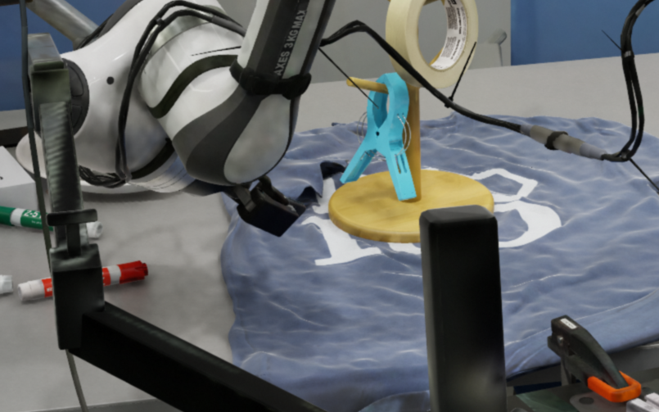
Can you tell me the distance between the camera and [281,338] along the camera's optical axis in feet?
6.903

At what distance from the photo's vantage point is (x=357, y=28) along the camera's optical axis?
1931mm

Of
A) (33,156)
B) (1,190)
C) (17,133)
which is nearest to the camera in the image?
(33,156)

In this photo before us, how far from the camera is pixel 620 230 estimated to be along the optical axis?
2.303 m

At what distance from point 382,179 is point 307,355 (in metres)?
0.383

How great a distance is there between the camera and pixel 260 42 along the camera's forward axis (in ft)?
6.052

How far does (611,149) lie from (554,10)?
61.4 cm

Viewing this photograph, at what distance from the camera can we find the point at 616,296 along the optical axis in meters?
2.157

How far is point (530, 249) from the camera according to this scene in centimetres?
226.6

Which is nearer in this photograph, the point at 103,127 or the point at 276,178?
the point at 103,127

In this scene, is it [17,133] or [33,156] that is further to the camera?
[17,133]

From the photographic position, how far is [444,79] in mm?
2277

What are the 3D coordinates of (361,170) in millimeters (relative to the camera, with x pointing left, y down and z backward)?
(-32, -35, -2349)

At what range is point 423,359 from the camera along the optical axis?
2.051 meters

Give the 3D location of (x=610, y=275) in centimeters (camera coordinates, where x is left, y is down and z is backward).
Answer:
(-26.1, 6.5, -220.7)

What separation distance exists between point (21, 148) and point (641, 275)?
0.692m

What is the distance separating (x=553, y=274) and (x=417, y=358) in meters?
0.221
